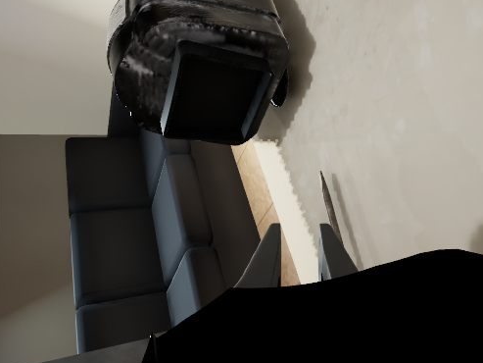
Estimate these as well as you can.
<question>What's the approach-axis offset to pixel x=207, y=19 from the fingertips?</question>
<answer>6.6in</answer>
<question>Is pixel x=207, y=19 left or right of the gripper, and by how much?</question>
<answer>left 2.2in</answer>
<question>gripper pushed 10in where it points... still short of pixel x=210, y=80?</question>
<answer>no</answer>
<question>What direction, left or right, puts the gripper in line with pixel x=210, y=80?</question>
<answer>left</answer>
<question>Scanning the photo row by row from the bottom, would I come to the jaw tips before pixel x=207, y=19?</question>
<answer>yes</answer>
